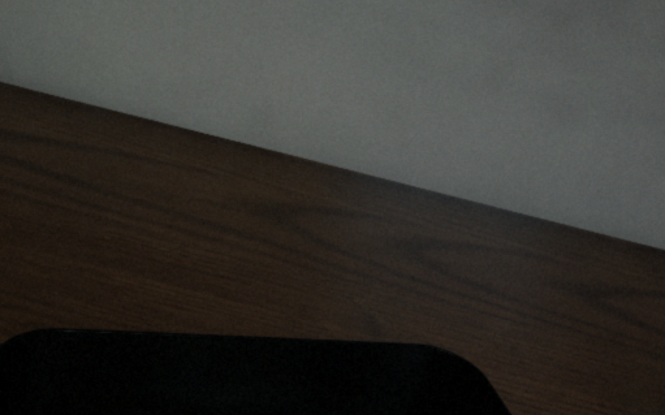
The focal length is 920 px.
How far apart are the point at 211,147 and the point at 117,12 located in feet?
0.36

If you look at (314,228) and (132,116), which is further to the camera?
(132,116)

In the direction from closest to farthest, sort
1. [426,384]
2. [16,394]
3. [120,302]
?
[16,394]
[426,384]
[120,302]

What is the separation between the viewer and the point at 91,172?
1.796 ft

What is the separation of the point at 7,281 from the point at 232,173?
0.647 feet

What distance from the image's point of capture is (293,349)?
1.164 feet

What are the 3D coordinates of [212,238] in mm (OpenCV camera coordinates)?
(-66, 17, 509)

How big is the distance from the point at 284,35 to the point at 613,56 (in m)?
0.22

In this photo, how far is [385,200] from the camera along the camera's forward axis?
61.4cm

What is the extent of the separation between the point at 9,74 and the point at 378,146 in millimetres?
259

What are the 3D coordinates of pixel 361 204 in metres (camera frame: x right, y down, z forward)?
(0.019, -0.002, 0.598)

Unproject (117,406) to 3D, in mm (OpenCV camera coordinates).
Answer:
(-78, 73, 339)

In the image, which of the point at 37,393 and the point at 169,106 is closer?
the point at 37,393

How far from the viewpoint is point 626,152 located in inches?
24.71

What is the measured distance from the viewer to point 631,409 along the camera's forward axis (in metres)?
0.45

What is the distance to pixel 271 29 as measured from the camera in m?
0.61

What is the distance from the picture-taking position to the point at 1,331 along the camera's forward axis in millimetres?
391

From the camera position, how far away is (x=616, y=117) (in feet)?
2.03

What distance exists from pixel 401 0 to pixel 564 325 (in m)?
0.23

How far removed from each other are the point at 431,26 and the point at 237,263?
0.722 feet

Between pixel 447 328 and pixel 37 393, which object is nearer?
pixel 37 393

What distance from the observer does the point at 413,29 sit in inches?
23.84

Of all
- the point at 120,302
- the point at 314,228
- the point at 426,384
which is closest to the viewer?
the point at 426,384
